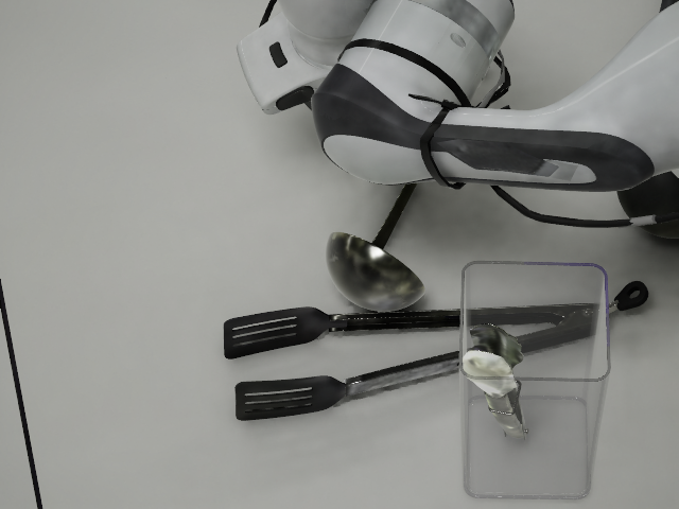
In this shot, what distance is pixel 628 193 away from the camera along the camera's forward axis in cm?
158.8

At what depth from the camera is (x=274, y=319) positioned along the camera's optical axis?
154.9cm

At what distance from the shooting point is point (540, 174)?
1.299 metres

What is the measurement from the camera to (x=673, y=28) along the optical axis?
49.02 inches

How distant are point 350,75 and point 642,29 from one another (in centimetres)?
20.9

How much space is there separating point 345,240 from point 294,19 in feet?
0.662

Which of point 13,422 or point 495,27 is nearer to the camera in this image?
point 495,27

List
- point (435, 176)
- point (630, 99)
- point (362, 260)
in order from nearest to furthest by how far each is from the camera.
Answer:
point (630, 99) < point (435, 176) < point (362, 260)

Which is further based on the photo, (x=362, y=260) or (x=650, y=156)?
(x=362, y=260)

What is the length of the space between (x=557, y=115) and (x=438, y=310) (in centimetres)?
32.8

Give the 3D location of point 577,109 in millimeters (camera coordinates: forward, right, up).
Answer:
(1266, 154, 94)

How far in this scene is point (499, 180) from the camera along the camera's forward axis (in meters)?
1.333

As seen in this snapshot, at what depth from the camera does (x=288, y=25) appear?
1.481 m

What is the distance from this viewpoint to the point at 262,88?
1.498 meters

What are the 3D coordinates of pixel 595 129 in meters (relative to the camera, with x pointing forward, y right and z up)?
(1.257, 0.165, 0.080)

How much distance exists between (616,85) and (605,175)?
2.39 inches

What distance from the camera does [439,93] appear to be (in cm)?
135.4
